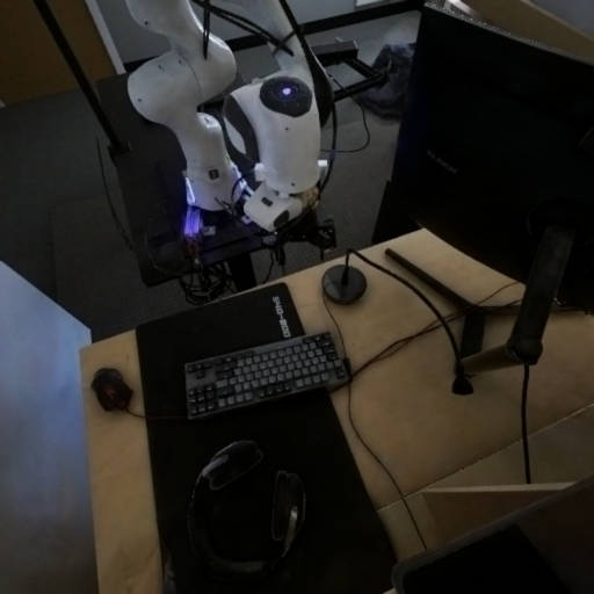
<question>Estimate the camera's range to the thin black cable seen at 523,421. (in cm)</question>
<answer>54.0 cm</answer>
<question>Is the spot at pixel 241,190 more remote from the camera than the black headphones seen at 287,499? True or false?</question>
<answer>True</answer>
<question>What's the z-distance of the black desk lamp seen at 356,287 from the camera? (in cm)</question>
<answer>89.9 cm</answer>
